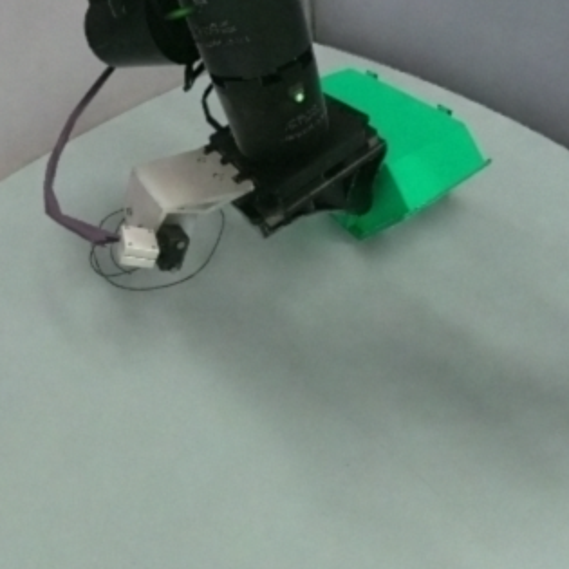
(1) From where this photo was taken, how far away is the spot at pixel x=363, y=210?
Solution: 12.6 in.
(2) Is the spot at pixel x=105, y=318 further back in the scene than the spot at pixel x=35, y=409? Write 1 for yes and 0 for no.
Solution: 1
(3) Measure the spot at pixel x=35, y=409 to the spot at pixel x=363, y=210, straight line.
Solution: 11.2 in.
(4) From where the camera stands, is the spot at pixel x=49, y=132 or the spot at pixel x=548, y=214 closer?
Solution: The spot at pixel x=548, y=214.
